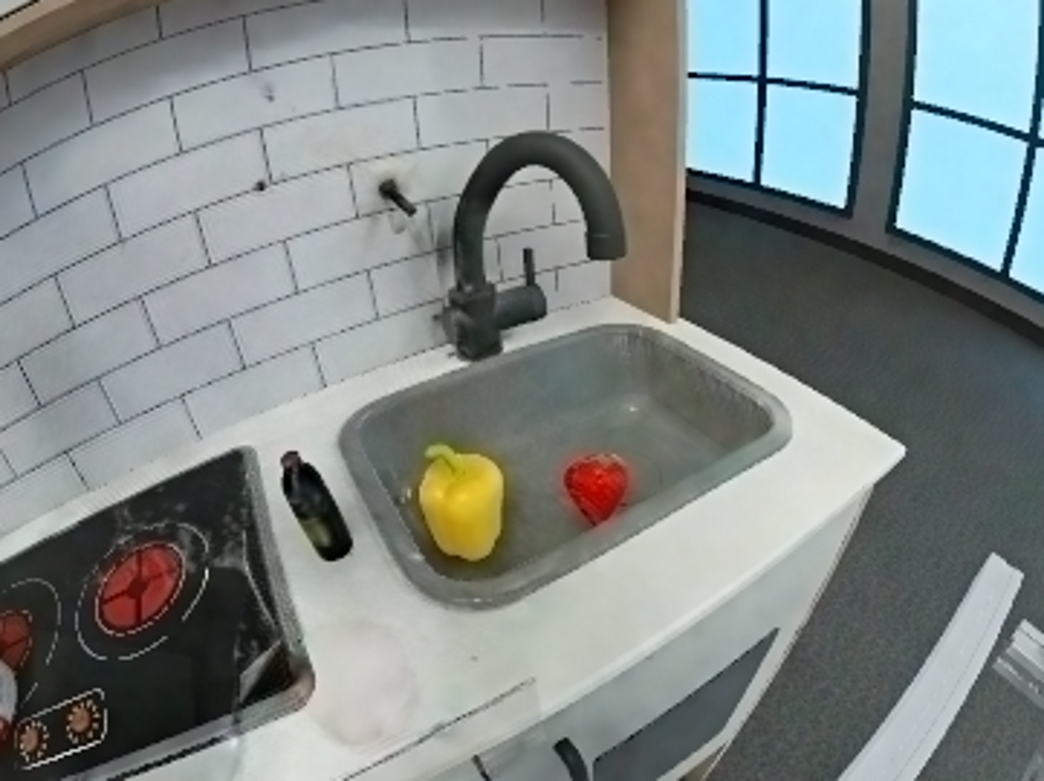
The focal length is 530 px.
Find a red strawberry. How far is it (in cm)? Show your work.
Pixel: (597, 487)
Edges: (572, 500), (630, 471)
Apparent span = √((630 - 572)² + (500 - 471)²) = 65 px
True span ≈ 3.9 cm
Depth = focal length × true span / apparent span = 530 × 3.9 / 65 = 31.8 cm
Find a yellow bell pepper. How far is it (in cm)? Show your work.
Pixel: (449, 496)
Edges: (456, 554), (464, 454)
Apparent span = √((464 - 456)² + (554 - 454)²) = 100 px
True span ≈ 5.8 cm
Depth = focal length × true span / apparent span = 530 × 5.8 / 100 = 30.7 cm
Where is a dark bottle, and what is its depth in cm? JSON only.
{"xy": [313, 519], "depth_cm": 20.8}
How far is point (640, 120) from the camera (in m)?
0.323
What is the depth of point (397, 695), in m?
0.178
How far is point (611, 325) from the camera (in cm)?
38.9
